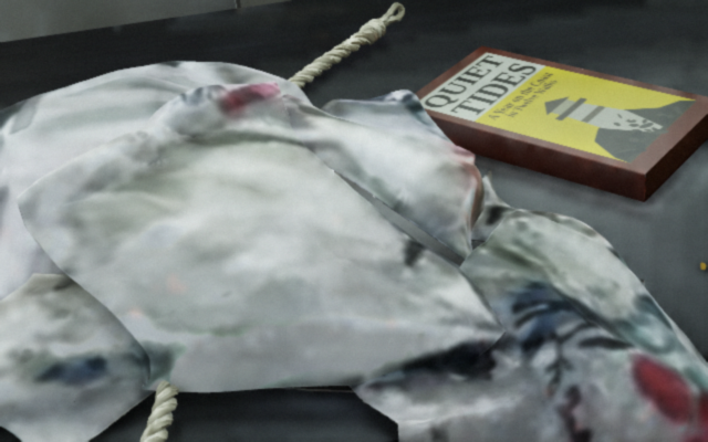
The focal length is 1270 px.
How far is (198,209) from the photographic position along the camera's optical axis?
65.7 centimetres

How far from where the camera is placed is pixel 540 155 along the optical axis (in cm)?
79.1

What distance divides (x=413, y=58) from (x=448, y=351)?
38.8 cm

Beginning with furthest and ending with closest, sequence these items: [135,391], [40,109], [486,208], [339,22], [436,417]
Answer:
[339,22], [40,109], [486,208], [135,391], [436,417]

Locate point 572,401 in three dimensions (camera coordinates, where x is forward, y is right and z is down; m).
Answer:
(0.595, 0.102, 0.085)

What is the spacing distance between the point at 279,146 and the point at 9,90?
35.6cm

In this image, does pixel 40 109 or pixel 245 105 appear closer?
pixel 245 105

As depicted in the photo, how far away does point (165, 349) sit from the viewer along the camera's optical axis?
2.078 feet

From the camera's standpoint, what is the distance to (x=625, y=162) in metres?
0.761

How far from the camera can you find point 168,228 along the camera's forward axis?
650 millimetres

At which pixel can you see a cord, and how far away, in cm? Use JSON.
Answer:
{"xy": [377, 27], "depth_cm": 98.0}

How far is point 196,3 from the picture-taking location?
1309mm

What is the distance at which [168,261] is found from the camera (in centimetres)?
64.3

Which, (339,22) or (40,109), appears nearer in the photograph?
(40,109)

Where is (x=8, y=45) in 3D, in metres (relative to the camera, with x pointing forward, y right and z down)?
(1.054, -0.287, -0.146)

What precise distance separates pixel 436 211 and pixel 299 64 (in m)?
0.313

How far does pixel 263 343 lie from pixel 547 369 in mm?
139

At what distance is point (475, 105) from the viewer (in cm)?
84.1

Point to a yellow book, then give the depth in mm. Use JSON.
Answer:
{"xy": [656, 130], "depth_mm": 789}
